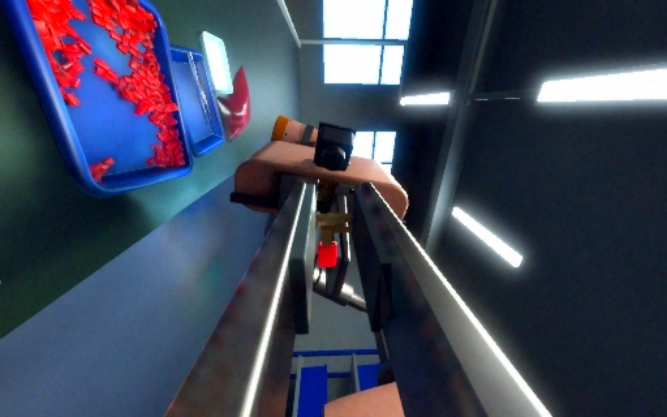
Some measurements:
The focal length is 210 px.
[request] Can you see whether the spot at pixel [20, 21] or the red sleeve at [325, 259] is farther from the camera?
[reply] The farther one is the spot at pixel [20, 21].
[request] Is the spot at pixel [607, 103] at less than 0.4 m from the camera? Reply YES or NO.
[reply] NO.
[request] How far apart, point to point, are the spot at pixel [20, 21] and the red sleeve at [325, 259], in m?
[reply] Best guess: 0.314 m.
